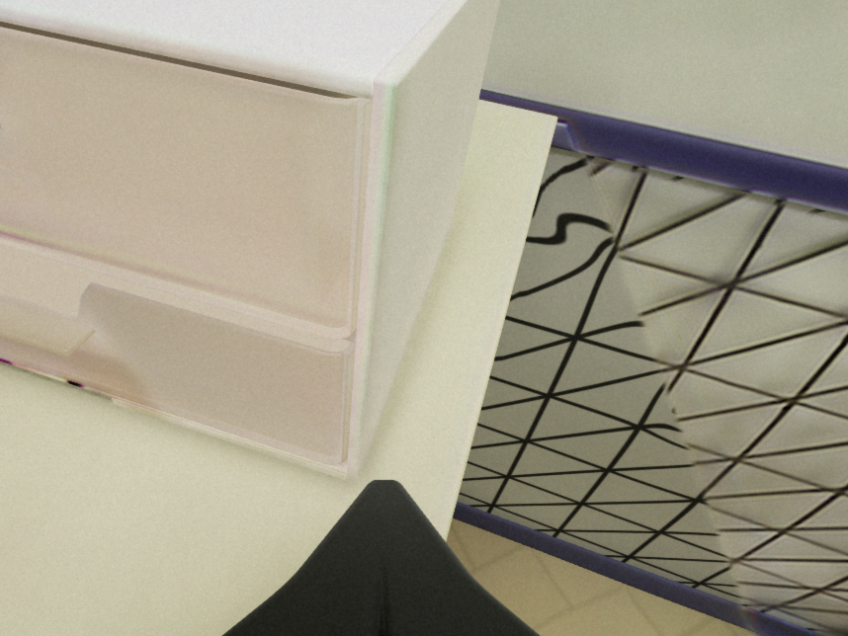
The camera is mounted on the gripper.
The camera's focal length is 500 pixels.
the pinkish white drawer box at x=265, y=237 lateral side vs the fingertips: left
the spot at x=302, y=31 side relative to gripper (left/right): left
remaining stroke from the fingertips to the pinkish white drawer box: 1.7 in
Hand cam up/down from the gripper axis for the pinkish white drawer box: up
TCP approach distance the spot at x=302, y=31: 1.5 in
